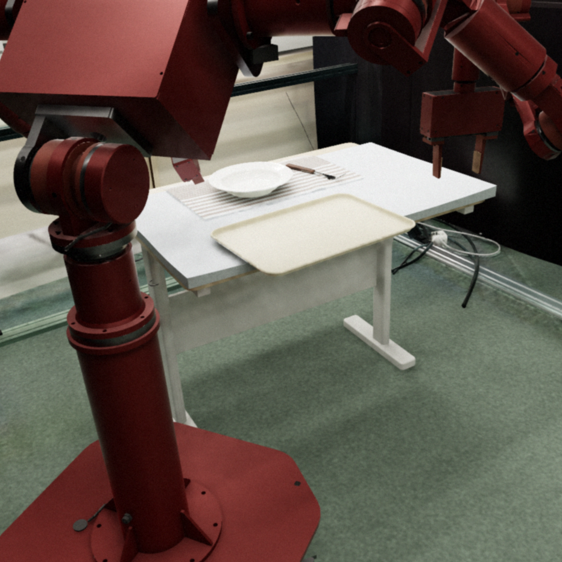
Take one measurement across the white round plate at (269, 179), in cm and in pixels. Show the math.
Physical size: about 20.7 cm
Edges: (208, 182), (291, 177)
Size in the image = sqrt((291 - 208)^2 + (182 - 177)^2) = 83 px
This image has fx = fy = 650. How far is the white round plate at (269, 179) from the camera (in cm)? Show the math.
Depth = focal length * physical size / size in the image = 650 * 20.7 / 83 = 162.1 cm
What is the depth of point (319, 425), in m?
1.831
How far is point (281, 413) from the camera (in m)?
1.888
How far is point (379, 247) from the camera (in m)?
1.962
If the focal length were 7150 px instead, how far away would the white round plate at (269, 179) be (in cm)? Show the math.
Depth = focal length * physical size / size in the image = 7150 * 20.7 / 83 = 1783.2 cm
